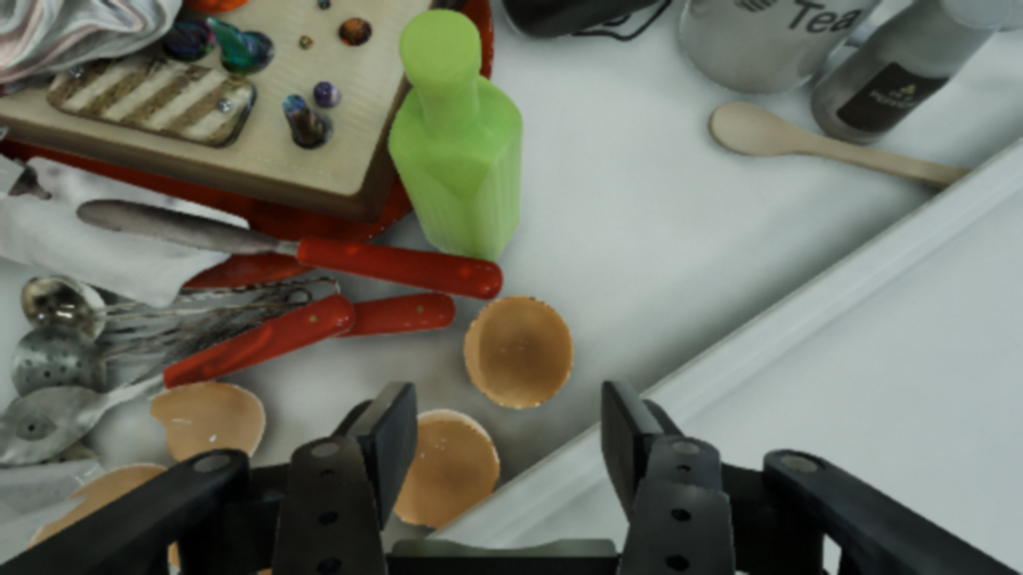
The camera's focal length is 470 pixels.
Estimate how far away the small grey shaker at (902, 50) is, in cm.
20.8
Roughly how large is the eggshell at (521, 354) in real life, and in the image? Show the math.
Physical span ≈ 4.6 cm
Endpoints: (479, 312), (558, 391)
Span in pixels = √((558 − 479)² + (391 − 312)²) = 112 px
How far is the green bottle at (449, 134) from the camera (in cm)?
15.8
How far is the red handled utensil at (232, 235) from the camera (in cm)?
21.1
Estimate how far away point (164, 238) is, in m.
0.204
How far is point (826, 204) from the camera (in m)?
0.238
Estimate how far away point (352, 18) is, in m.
0.205
